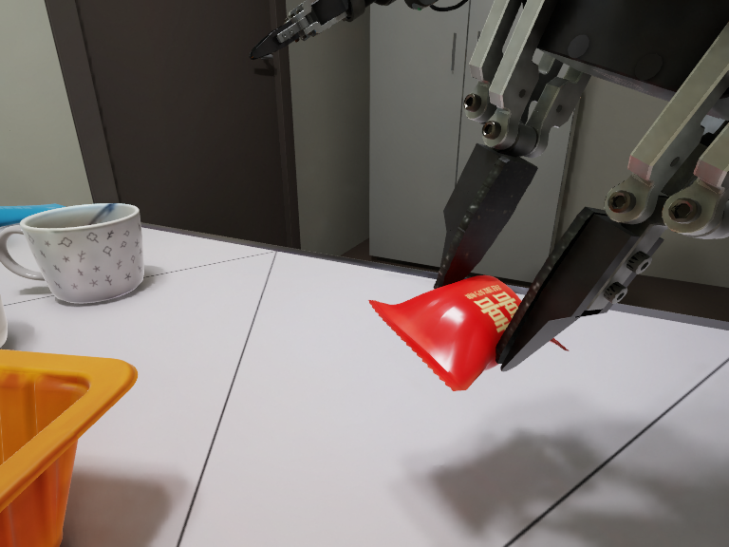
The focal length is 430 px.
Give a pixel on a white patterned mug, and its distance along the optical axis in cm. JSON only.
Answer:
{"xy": [81, 237], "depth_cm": 32.1}

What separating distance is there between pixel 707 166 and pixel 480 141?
6.349 ft

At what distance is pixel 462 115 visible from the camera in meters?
1.88

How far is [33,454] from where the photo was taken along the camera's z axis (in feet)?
0.39

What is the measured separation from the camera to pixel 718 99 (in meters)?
0.09

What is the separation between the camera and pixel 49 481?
140 mm

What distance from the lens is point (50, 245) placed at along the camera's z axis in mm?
319

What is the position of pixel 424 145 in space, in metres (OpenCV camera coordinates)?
(0.282, -0.596, 2.003)

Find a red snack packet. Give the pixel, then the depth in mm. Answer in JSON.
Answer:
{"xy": [439, 317], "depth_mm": 141}

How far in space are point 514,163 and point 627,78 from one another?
0.04 metres

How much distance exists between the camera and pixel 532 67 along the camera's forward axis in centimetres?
12.5

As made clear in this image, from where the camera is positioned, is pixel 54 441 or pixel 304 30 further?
pixel 304 30

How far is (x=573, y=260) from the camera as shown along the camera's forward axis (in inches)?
4.57

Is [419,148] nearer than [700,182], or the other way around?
[700,182]

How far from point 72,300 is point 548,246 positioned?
6.200 ft

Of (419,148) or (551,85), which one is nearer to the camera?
(551,85)

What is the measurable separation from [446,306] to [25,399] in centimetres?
15.7

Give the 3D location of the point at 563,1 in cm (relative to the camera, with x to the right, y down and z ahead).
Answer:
(5.4, -7.4, 11.7)

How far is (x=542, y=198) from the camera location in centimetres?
185.2
